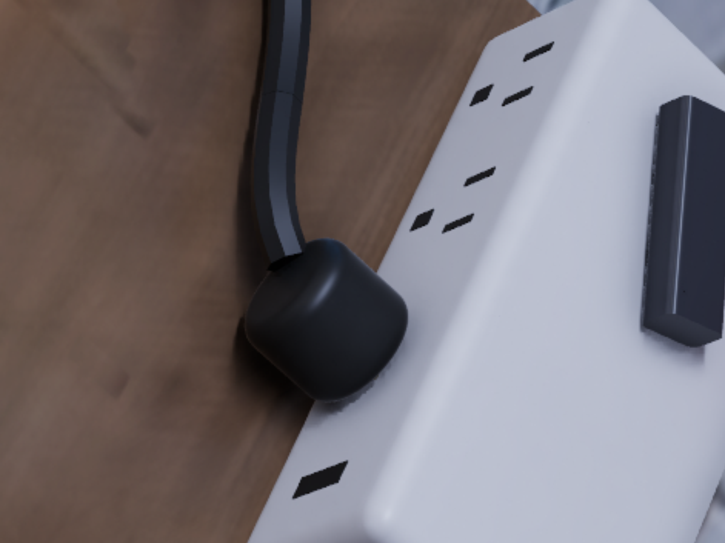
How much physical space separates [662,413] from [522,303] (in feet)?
0.121

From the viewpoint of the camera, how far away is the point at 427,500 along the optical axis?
0.759 m

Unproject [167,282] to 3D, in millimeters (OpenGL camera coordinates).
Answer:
(-36, -2, -791)

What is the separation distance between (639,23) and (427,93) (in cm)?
4.6

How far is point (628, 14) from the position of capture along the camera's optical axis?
2.711ft

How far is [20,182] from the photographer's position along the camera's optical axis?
775mm

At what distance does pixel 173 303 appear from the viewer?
0.791 m

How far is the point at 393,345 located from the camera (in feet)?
2.573

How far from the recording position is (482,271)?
2.580ft

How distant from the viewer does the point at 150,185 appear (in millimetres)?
795

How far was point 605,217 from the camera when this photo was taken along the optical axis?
80.7cm

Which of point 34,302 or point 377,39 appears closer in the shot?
point 34,302

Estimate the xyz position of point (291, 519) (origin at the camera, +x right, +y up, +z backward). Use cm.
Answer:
(-1.3, -4.4, -77.4)

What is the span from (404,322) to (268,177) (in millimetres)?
37

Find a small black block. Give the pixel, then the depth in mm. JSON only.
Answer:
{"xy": [691, 239], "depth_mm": 806}

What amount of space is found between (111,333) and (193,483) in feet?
0.102
